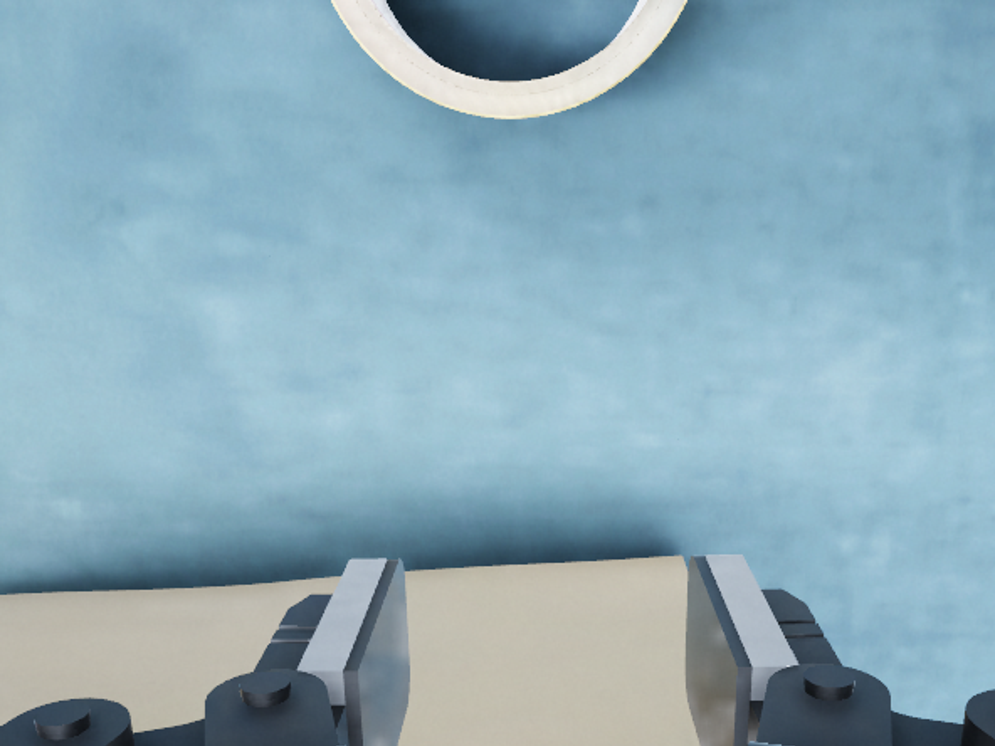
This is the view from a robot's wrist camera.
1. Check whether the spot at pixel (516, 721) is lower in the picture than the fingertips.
Yes.
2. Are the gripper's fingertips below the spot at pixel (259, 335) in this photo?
Yes.
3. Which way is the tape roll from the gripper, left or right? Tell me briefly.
Going by the photo, left.
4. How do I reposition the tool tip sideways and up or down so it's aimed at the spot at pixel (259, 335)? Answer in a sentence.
Translate 0.084 m left and 0.005 m up.
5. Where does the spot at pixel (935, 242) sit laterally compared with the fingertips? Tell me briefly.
Should be 0.113 m right.
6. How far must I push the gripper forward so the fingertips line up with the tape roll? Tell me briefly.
Approximately 0.150 m.
